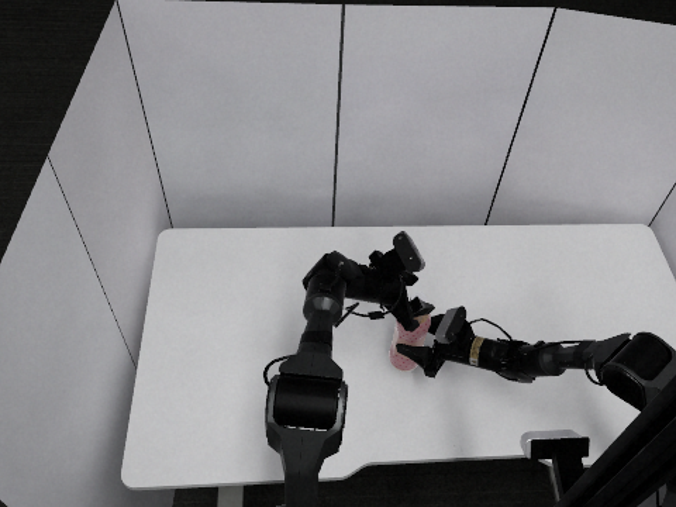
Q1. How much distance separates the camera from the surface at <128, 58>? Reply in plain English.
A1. Seen from the camera, the surface at <128, 58> lies at a depth of 1.26 m.

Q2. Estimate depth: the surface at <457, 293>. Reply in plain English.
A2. In camera coordinates, the surface at <457, 293> has a depth of 1.46 m.

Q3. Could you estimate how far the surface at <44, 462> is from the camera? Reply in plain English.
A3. The camera sees the surface at <44, 462> at a depth of 0.96 m.

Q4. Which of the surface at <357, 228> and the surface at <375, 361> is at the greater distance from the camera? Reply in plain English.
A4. Comparing how far the surface at <357, 228> and the surface at <375, 361> are from the camera, the farther is the surface at <357, 228>.

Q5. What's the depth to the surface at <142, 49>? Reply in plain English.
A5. The surface at <142, 49> lies at roughly 1.26 m from the camera.

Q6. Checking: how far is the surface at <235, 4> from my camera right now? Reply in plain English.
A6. The surface at <235, 4> sits 1.19 m from the camera.

